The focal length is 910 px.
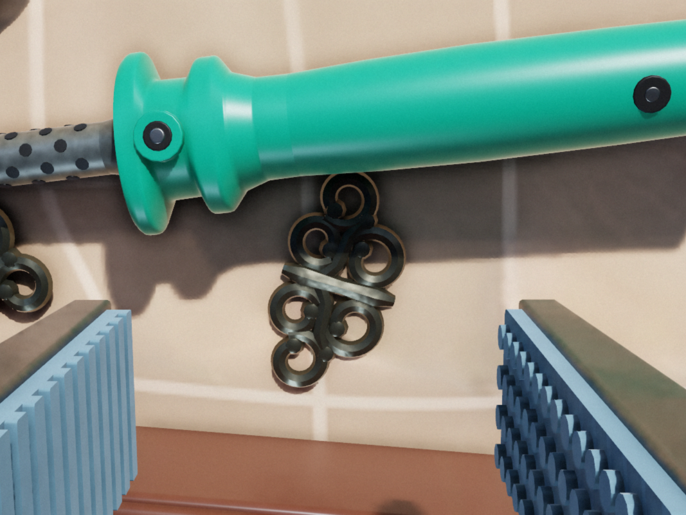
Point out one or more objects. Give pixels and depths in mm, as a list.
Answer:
- dark metal ornament (366, 299): 179 mm
- green soldering iron (240, 119): 154 mm

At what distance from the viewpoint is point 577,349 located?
92 millimetres

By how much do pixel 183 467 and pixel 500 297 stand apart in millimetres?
70

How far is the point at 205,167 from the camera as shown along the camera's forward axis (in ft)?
0.51

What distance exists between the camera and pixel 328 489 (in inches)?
6.47

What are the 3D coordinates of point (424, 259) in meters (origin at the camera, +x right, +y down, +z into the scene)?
(0.016, 0.000, 0.180)

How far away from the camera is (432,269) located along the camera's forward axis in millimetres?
180

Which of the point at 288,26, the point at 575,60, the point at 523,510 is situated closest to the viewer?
the point at 523,510

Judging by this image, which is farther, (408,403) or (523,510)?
(408,403)

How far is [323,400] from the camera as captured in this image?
186 millimetres

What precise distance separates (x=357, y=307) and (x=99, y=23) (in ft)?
0.24

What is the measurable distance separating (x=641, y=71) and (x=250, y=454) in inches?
3.95

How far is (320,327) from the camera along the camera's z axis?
18.0 centimetres

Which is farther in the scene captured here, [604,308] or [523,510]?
[604,308]

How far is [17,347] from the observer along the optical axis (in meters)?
0.09

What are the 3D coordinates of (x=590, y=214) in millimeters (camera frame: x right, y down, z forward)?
(49, -9, 179)

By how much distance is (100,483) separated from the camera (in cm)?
10.0

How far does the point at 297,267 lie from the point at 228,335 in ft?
0.07
